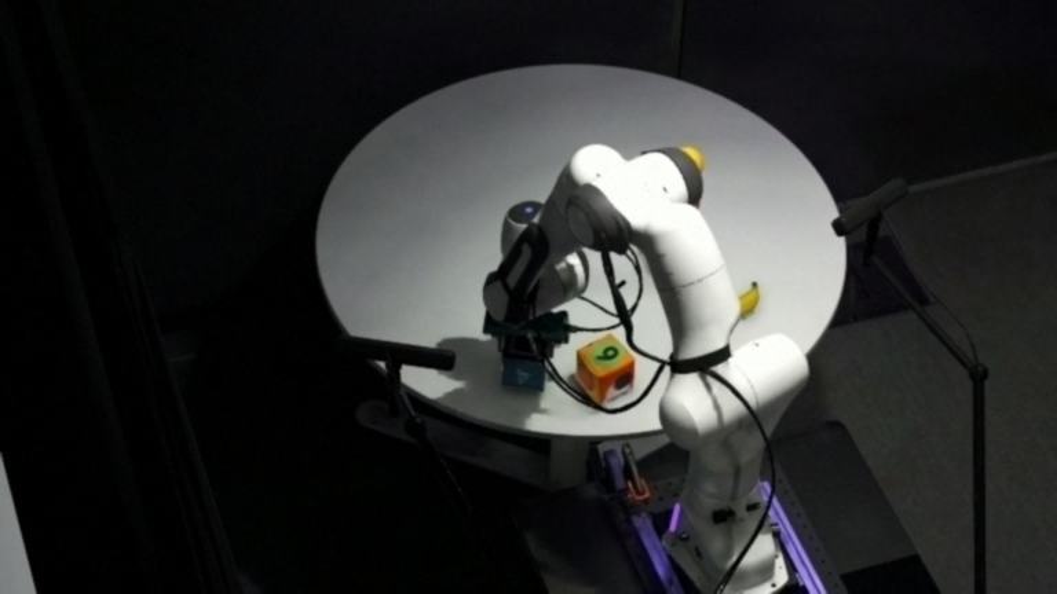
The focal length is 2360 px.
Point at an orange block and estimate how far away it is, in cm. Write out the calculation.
Pixel: (599, 367)
Edge pixels: (592, 342), (618, 394)
Size in the image = √((618 - 592)² + (394 - 342)²) = 58 px
Physical size ≈ 10.3 cm
Depth = focal length × physical size / size in the image = 2360 × 10.3 / 58 = 419.1 cm
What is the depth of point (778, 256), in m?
4.43
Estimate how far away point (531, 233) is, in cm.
371.2
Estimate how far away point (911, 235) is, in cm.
550.6
